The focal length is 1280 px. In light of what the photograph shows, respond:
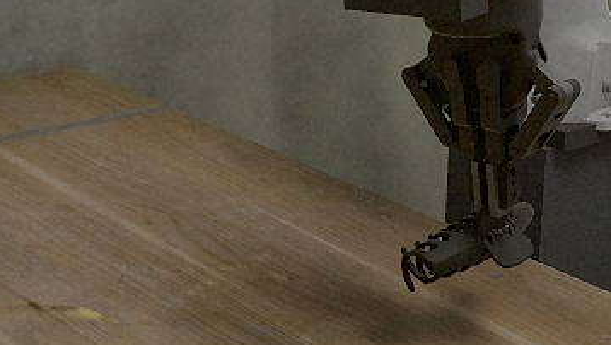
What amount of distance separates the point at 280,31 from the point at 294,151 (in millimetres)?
175

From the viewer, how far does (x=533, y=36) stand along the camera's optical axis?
774 millimetres

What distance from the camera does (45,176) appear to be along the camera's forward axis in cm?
118.9

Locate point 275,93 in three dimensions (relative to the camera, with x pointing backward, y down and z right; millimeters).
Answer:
(-1764, -109, -41)

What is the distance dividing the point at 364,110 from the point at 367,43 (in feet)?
0.323

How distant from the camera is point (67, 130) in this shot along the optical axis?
132.7 cm

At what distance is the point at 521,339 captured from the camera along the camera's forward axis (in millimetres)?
872

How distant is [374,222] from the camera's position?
1080 mm

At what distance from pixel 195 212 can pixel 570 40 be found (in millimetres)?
441

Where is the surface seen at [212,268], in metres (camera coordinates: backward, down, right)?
(-0.985, 0.074, -0.071)

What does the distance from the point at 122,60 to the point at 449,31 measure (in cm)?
90.0

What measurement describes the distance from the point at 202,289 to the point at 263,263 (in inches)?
2.58

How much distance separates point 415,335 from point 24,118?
0.639 metres

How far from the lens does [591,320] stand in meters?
0.901

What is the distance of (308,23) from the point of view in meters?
1.767

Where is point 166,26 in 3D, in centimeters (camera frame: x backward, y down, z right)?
(-163.7, -18.7, -17.8)

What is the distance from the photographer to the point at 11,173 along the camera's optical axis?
1.197 metres

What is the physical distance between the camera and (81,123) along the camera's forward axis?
135.0cm
